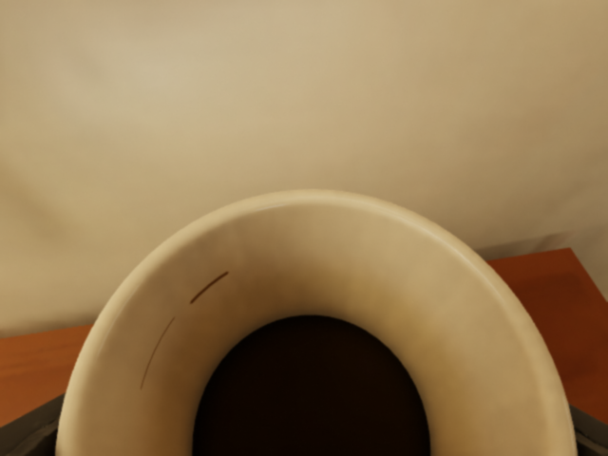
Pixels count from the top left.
### From where this photo was taken, how far away is the spot at pixel (x=462, y=323) (metres)?
Its depth is about 0.084 m.

### From where this photo was taken, how far away is the spot at pixel (x=523, y=312) (metres)?
Its depth is about 0.067 m.

### From where this photo was taken, how far away is the spot at pixel (x=180, y=268) (metres)?
Its depth is about 0.081 m.

### From where this photo was taken, how far away is the spot at pixel (x=88, y=330) (metres)?
Its depth is about 0.186 m.

### From where this photo was taken, how far away is the spot at pixel (x=176, y=415) (metres)?
Its depth is about 0.101 m.

### From where this photo was taken, how far away is the spot at pixel (x=58, y=365) (metres)?
Its depth is about 0.177 m.

